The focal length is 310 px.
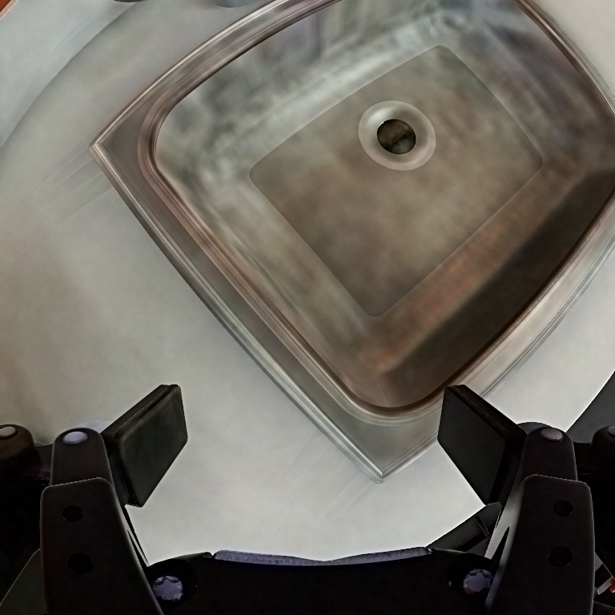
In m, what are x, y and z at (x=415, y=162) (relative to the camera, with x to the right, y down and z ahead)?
(0.117, -0.158, 0.299)

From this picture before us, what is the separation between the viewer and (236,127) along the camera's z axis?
27.3 centimetres

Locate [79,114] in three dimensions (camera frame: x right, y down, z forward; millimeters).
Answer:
(-200, -169, 182)

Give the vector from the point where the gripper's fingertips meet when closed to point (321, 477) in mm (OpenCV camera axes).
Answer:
(8, 99, 111)

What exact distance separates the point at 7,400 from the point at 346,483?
1.193ft

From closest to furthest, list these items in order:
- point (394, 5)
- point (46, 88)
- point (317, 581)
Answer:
point (317, 581), point (46, 88), point (394, 5)

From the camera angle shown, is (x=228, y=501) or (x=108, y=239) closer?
(x=108, y=239)

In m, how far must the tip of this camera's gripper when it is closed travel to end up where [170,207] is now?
0.166

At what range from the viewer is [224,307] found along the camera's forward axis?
0.657ft

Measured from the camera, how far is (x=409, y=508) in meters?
0.221

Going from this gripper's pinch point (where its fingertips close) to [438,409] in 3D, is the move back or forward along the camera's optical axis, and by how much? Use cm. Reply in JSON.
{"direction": "forward", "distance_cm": 10.2}

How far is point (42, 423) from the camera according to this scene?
0.218 meters

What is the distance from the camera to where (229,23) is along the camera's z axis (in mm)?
173

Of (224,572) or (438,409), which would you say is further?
(438,409)

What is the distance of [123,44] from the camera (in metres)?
0.173

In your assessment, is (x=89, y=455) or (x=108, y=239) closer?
(x=89, y=455)

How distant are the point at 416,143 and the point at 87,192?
13.02 inches

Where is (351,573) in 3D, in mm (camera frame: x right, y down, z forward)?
(5, 32, 27)

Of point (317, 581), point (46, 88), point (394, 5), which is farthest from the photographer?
point (394, 5)

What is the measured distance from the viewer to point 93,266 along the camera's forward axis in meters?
0.199

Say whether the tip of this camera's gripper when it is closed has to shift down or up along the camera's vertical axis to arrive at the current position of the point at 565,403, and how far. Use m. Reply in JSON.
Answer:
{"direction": "down", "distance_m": 0.056}

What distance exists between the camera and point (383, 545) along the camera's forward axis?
0.747 ft

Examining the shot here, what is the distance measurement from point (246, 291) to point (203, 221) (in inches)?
2.39

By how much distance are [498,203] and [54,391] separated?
1.653 ft

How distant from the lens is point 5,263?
19.9 centimetres

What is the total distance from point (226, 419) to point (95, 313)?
0.131 m
